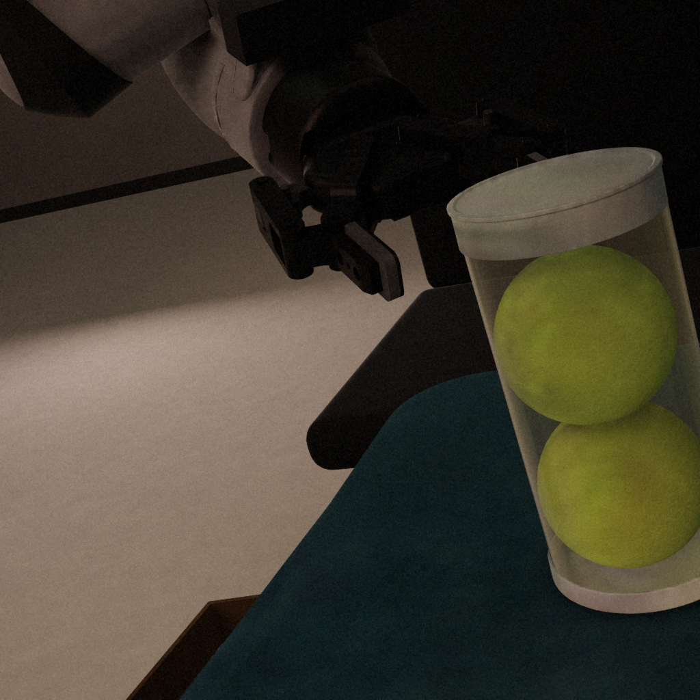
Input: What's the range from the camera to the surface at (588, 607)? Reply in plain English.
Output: I'd estimate 452 millimetres.
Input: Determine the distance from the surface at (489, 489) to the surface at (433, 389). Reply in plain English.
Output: ~150 millimetres
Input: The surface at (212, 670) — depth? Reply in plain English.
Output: About 486 millimetres from the camera.
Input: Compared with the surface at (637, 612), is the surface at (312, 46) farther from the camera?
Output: Yep
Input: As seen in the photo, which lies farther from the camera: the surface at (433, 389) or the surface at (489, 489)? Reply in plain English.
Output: That would be the surface at (433, 389).
